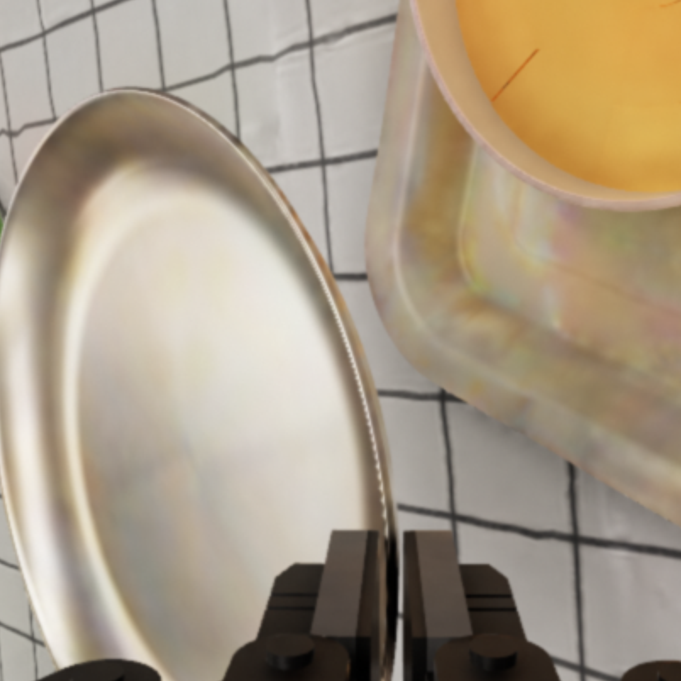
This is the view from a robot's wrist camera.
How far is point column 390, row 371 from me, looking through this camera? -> 35.3 centimetres
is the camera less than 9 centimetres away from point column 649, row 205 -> No
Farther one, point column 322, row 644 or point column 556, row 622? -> Point column 556, row 622
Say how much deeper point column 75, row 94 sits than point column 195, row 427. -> 27.9 centimetres
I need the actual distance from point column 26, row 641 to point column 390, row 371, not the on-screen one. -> 35.9 centimetres
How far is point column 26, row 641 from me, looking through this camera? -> 61.4 centimetres
